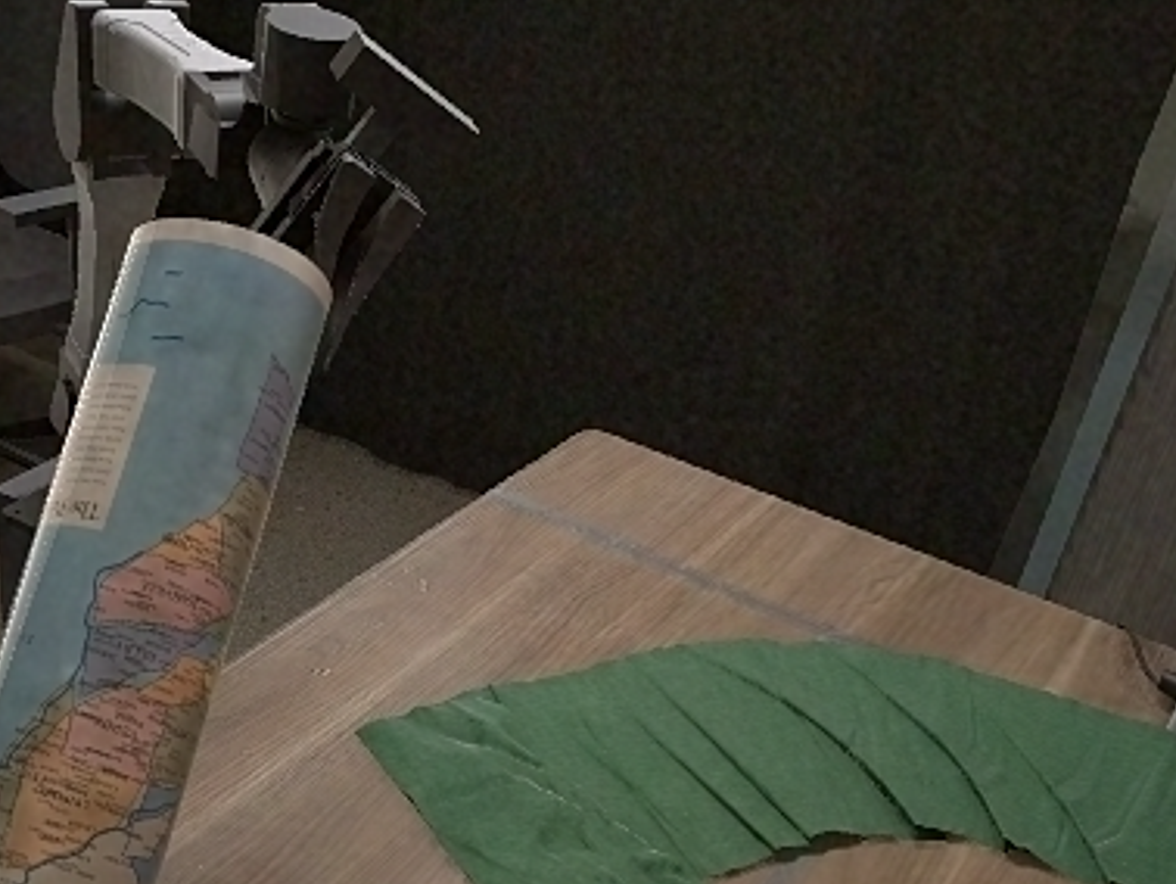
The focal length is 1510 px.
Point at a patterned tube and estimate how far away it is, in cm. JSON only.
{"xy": [119, 558], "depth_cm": 75.4}
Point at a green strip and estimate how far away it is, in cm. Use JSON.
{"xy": [570, 857], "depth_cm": 107.5}
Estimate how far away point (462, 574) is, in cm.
138.8
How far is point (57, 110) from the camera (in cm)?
119.3
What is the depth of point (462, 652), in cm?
128.4
